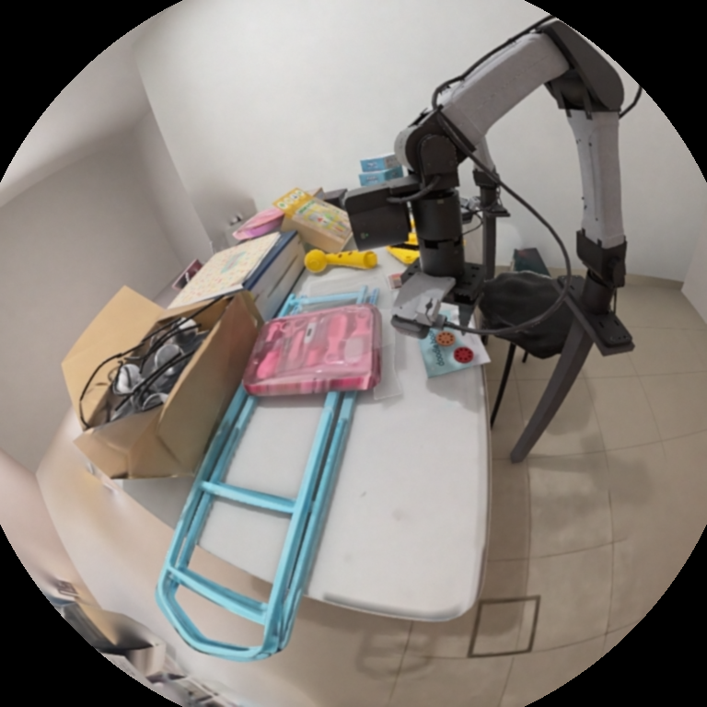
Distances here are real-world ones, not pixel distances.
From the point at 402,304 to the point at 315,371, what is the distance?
0.498ft

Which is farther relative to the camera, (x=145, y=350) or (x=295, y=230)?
(x=295, y=230)

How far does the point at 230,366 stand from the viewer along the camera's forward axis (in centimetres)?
40.9

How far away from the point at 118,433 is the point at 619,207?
2.480 ft

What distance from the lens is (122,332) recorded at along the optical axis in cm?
41.0

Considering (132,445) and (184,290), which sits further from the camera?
(184,290)

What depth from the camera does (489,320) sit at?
0.714 meters

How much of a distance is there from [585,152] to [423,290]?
30.3 cm

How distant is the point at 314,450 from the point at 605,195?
504 millimetres

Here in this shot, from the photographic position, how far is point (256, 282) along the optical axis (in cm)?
50.4

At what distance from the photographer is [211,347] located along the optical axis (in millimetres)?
365

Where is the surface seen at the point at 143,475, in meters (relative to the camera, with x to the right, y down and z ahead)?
(-0.262, 0.152, 0.242)

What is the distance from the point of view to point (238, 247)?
0.688 meters

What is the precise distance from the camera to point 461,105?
0.161 m

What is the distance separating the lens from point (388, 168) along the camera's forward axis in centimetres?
84.2

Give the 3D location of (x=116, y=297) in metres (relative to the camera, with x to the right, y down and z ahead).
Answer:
(-0.545, -0.128, 0.445)

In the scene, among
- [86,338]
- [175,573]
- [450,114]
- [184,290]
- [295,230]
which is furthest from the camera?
[295,230]
